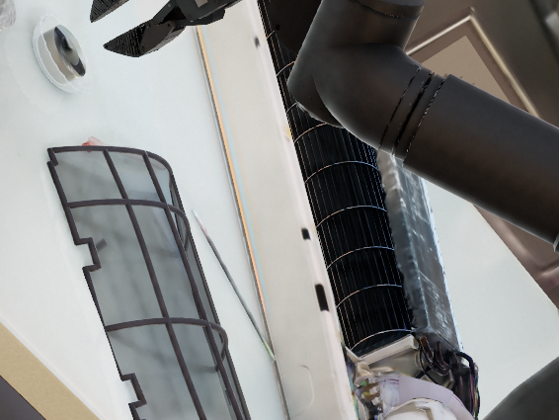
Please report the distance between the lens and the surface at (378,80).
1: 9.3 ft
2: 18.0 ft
1: 9.3 ft
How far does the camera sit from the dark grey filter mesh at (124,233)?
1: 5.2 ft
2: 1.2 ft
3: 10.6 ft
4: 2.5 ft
3: 10.6 ft
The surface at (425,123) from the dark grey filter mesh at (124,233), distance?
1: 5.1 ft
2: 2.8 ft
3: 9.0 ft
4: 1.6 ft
4: 1.6 ft
